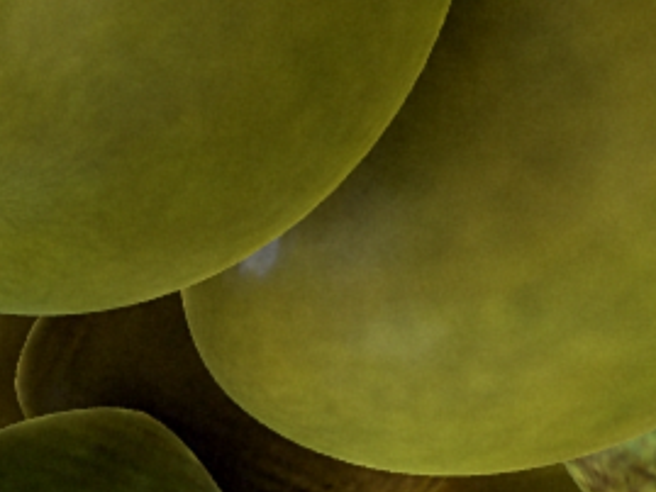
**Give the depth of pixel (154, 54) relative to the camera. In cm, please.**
9 cm

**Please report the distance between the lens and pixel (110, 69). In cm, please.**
9 cm

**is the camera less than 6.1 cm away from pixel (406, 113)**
no

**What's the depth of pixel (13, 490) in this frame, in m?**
0.17 m

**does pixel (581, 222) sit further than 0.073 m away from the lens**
yes

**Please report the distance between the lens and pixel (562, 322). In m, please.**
0.14 m

